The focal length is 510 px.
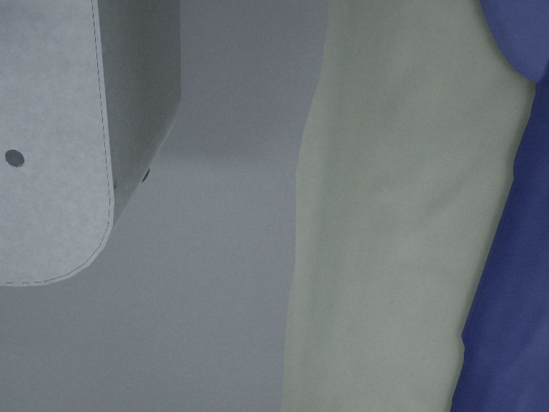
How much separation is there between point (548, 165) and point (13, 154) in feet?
1.022

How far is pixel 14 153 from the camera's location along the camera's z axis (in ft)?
1.087

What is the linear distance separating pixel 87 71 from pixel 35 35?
1.34 inches

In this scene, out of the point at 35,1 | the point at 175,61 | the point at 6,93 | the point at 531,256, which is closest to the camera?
the point at 531,256

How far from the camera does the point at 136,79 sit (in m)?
0.383

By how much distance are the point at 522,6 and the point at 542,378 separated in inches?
5.37

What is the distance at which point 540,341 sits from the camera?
0.183m

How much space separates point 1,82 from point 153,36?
149mm

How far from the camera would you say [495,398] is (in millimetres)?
198

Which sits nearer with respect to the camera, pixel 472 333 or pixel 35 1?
pixel 472 333

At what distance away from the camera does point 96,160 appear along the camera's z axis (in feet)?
1.092

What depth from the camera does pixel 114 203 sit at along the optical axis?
1.145 feet

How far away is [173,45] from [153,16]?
0.093 metres

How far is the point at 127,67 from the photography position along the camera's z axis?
356 mm

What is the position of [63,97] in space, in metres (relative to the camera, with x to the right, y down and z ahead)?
(-0.130, -0.067, 0.313)

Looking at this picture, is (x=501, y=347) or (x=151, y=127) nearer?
(x=501, y=347)

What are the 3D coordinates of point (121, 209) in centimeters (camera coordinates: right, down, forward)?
(-11.3, 0.3, 37.4)

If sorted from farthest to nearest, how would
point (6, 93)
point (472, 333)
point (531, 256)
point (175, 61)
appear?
point (175, 61) → point (6, 93) → point (472, 333) → point (531, 256)

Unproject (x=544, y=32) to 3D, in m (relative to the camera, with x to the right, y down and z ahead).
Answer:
(0.072, -0.046, 0.135)

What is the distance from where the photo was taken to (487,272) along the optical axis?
17.7 cm

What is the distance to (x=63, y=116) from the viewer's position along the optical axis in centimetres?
31.9

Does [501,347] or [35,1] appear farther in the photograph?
[35,1]

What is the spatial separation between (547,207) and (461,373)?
0.260 feet
